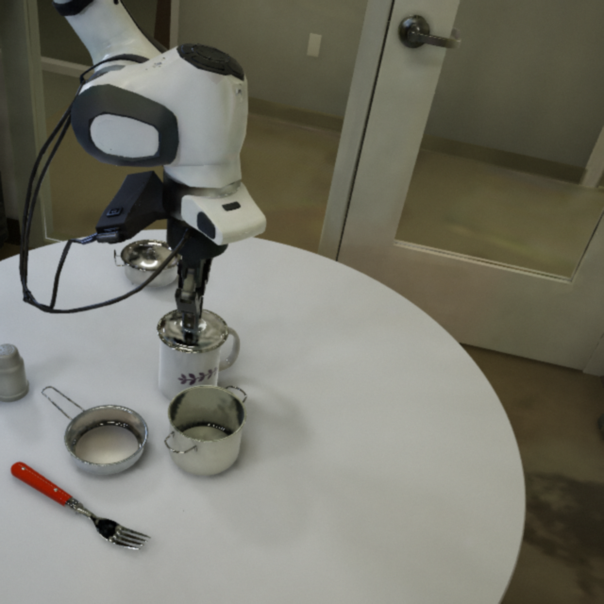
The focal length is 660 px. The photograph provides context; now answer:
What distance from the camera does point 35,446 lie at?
2.671ft

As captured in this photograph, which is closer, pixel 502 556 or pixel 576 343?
pixel 502 556

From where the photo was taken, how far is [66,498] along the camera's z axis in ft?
2.454

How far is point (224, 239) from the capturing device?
0.704 meters

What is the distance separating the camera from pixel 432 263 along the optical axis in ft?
7.212

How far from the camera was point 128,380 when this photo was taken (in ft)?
3.052

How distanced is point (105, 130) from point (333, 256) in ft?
5.290

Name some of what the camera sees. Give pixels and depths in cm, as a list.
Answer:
- steel lid (170, 335): 86.3 cm
- red handled fork (39, 484): 75.7 cm
- steel pot (208, 413): 87.6 cm
- small steel pan (101, 441): 83.6 cm
- white mug (187, 368): 86.8 cm

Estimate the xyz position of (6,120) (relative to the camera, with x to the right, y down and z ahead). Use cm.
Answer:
(-97.4, -59.8, 217.6)

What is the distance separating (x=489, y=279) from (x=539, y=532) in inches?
32.23

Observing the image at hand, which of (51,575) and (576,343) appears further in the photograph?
(576,343)

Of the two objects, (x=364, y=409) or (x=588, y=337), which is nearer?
(x=364, y=409)

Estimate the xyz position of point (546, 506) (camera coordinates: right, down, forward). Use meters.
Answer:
(0.674, 0.563, 1.821)

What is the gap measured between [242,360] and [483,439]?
371 millimetres

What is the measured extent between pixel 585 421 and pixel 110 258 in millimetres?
1648

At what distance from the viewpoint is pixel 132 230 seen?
72.3cm

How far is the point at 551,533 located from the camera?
174.8cm

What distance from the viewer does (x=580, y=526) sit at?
5.850 ft
